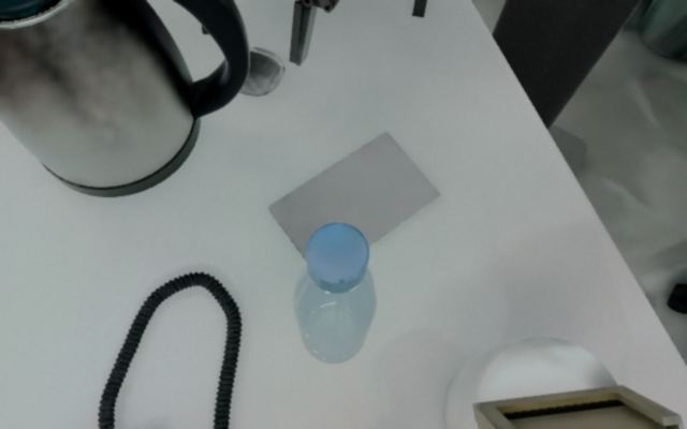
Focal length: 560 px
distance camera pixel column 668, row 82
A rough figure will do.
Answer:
It's roughly 1.52 meters from the lens.
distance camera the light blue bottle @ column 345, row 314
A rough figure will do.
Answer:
It's roughly 0.32 meters from the lens.
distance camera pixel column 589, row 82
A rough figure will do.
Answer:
It's roughly 1.51 meters from the lens.
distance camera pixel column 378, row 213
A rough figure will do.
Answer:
It's roughly 0.52 meters from the lens.
